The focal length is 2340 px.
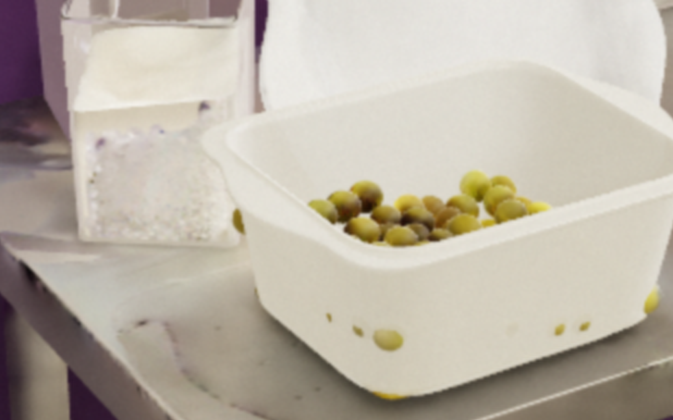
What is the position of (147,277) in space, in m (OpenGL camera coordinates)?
(-0.103, -0.037, -1.282)

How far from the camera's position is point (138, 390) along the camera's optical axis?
3.883 feet

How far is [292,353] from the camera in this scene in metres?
1.209

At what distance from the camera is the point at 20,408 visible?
152.4 cm

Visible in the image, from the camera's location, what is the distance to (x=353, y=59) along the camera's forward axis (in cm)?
132.2

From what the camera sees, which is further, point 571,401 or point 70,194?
point 70,194

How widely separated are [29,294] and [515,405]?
0.294 meters

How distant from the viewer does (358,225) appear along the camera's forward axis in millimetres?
1240

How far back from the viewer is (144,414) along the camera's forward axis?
1183mm

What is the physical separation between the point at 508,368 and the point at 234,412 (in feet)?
0.475

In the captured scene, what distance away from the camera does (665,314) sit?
124.6 cm

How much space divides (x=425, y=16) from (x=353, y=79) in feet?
0.197

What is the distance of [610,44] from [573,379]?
273mm

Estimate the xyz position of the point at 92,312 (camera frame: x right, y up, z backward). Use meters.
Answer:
(-0.129, -0.054, -1.247)

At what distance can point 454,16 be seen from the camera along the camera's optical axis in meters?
1.349

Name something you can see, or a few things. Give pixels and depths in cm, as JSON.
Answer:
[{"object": "white plastic grape container", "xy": [619, 203], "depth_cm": 115.0}]
